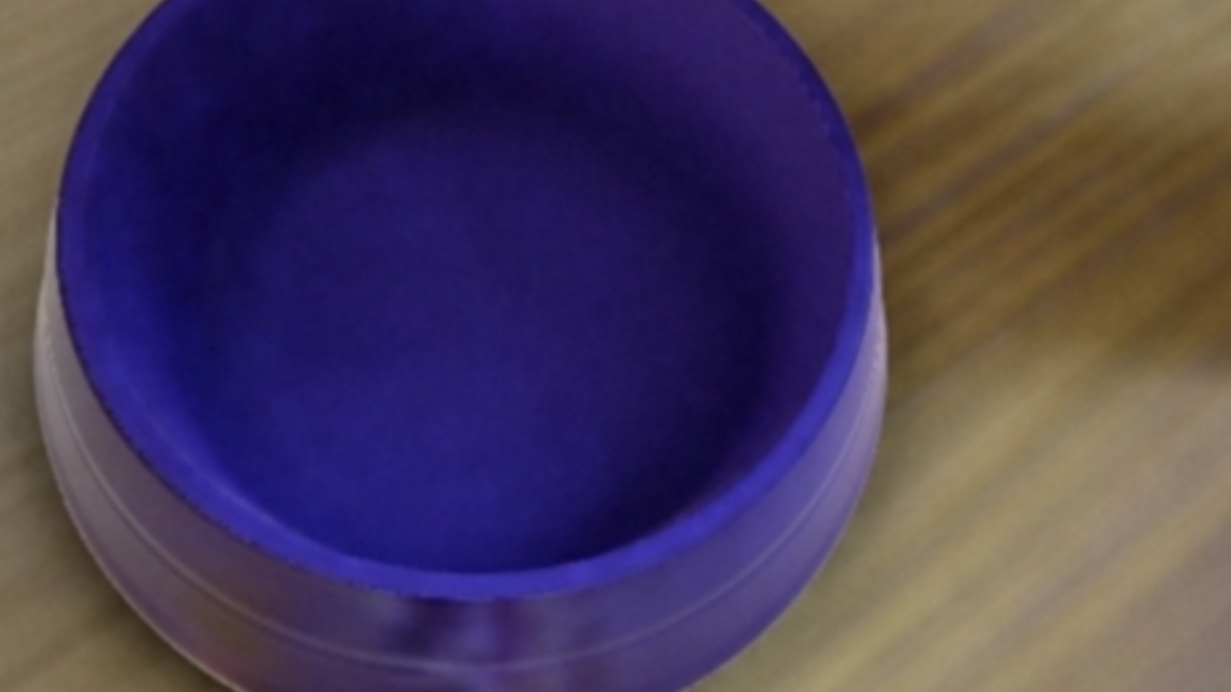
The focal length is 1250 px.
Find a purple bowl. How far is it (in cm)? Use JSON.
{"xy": [622, 346], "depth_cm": 18.1}
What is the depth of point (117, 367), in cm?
13.9
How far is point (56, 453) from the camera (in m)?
0.16
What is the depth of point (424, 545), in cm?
16.6
